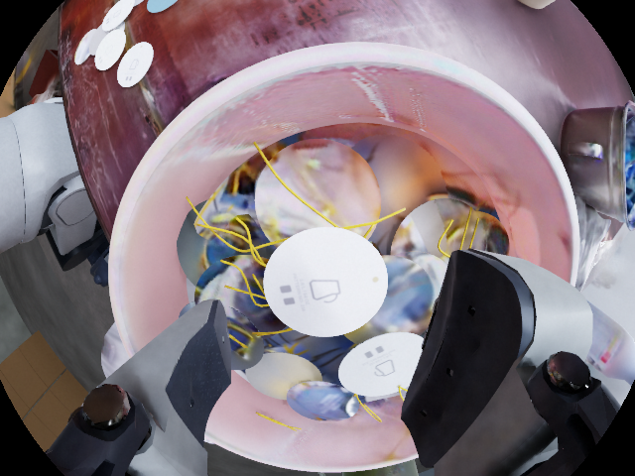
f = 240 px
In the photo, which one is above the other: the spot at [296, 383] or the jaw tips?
the jaw tips
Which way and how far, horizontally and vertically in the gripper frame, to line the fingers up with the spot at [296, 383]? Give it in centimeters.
1.6 cm to the left and 9.1 cm down
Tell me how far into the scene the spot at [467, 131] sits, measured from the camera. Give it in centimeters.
7.9 cm
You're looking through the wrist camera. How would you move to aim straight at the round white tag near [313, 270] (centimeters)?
0.4 cm to the left and 0.5 cm up
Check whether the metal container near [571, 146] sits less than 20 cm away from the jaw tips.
no
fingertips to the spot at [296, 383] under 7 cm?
no
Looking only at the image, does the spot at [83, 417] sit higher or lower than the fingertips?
lower
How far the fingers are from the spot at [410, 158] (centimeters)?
7.6 cm
